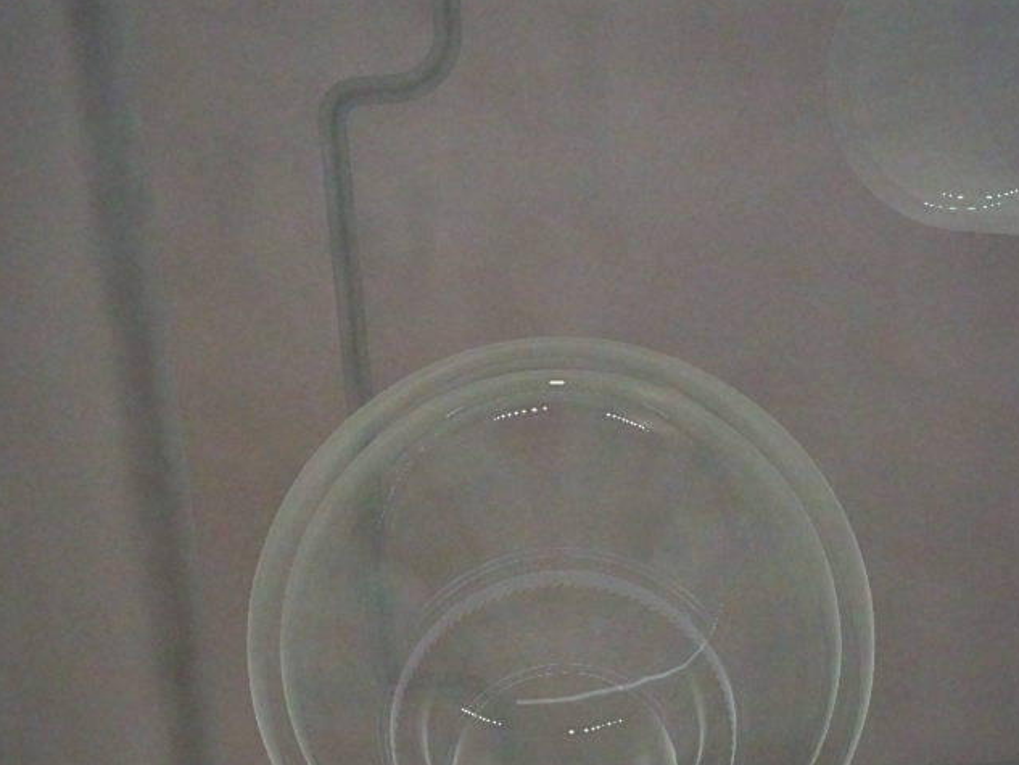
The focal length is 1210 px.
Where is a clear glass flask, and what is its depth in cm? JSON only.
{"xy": [564, 616], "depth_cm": 12.0}
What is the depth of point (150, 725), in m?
0.185
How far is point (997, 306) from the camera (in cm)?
18.2
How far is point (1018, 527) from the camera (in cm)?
18.9
